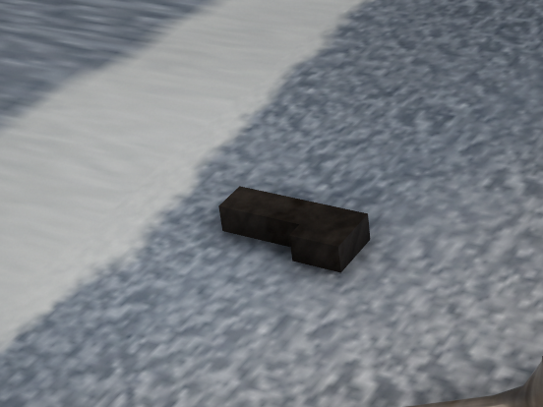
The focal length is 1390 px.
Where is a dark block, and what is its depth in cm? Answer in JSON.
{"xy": [304, 228], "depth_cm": 40.0}
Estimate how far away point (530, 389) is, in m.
0.31
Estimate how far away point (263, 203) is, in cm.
41.4
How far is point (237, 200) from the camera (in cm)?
41.7
